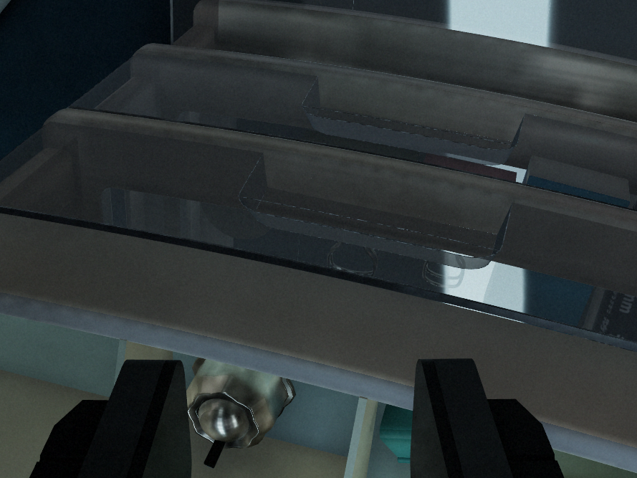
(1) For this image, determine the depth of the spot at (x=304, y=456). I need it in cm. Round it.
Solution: 21cm.
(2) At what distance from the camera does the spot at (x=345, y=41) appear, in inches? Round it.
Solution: 14in.
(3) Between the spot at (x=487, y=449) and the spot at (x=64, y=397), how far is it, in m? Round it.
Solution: 0.16m.
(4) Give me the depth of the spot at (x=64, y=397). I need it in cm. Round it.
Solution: 22cm.
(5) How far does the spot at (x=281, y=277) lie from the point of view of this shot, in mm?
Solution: 188mm.
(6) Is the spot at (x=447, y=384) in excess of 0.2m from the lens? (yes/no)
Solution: No.
